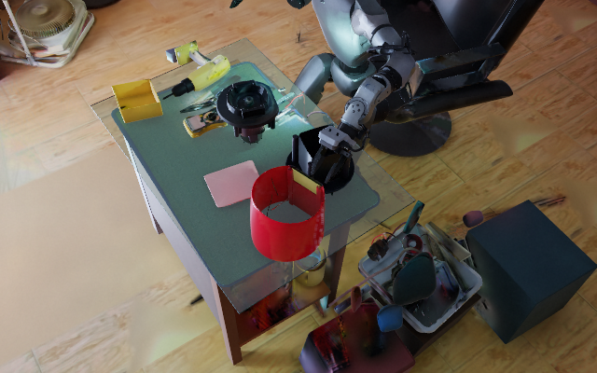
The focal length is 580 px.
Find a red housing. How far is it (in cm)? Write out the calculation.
Position in the image: (296, 186)
Opposite edges: (287, 165), (287, 262)
Apparent span = 262 - 165 = 97 px
True span: about 24.4 cm
Distance from the camera = focal length * true span / apparent span = 580 * 24.4 / 97 = 145.9 cm
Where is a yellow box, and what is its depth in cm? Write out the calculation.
Position in the image: (139, 103)
Opposite edges: (117, 104), (157, 96)
Apparent span = sqrt((157 - 117)^2 + (104 - 96)^2) = 41 px
True span: about 12.9 cm
Distance from the camera = focal length * true span / apparent span = 580 * 12.9 / 41 = 182.5 cm
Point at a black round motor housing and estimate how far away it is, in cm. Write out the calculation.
Position in the image: (240, 104)
Opposite edges: (231, 84), (264, 127)
Apparent span = sqrt((264 - 231)^2 + (127 - 84)^2) = 54 px
True span: about 15.3 cm
Distance from the camera = focal length * true span / apparent span = 580 * 15.3 / 54 = 164.3 cm
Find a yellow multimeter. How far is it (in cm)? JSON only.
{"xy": [206, 118], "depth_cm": 176.2}
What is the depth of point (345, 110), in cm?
132.8
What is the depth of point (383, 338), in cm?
184.7
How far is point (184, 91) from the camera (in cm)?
182.7
